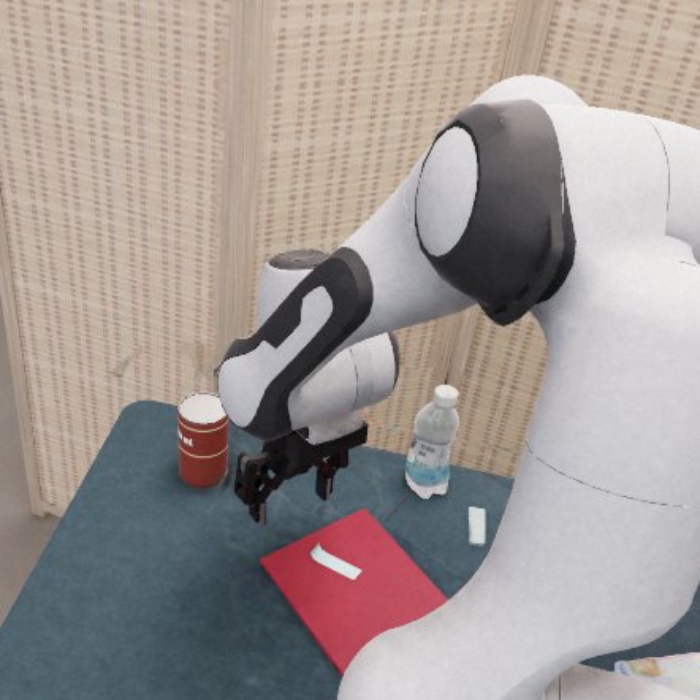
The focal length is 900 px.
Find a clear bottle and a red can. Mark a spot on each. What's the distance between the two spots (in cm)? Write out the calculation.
Clear bottle: pixel (423, 442), depth ~ 117.8 cm
Red can: pixel (200, 453), depth ~ 116.6 cm
Gap across the image ~ 29.3 cm
Depth gap = 117.8 - 116.6 = 1.2 cm
Total distance = sqrt(gap across the image**2 + depth gap**2) = sqrt(29.3**2 + 1.2**2) = 29.3 cm
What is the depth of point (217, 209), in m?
1.462
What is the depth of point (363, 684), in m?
0.549
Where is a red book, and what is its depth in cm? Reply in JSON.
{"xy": [331, 596], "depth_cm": 106.8}
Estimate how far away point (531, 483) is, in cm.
48.4
